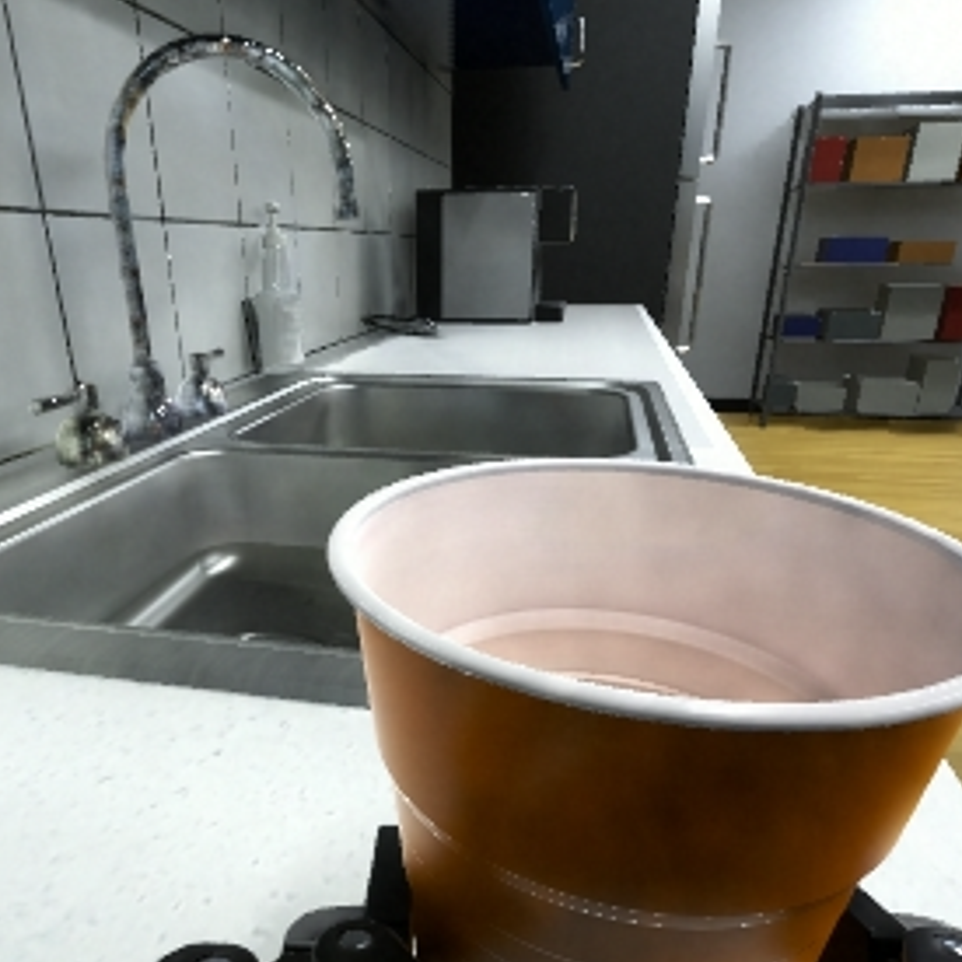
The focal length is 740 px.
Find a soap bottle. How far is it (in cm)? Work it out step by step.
Pixel: (281, 295)
Opposite edges: (269, 203), (284, 373)
Span in the image = √((284 − 269)² + (373 − 203)²) = 171 px
True span ≈ 22.7 cm
Distance = focal length × true span ÷ span in the image = 740 × 22.7 ÷ 171 = 98.2 cm
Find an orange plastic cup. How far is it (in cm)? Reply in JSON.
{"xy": [708, 690], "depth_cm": 15.0}
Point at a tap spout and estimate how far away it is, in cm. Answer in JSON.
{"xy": [211, 43], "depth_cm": 62.4}
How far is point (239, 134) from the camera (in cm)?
100.8
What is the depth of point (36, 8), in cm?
64.2
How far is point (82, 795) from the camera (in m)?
0.25
